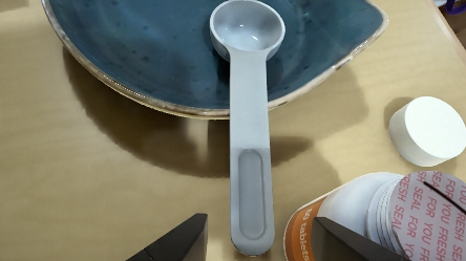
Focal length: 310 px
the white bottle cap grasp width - 4.6 centimeters
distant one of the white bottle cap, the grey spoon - the white bottle cap
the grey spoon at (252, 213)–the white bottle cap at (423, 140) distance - 13.0 centimeters
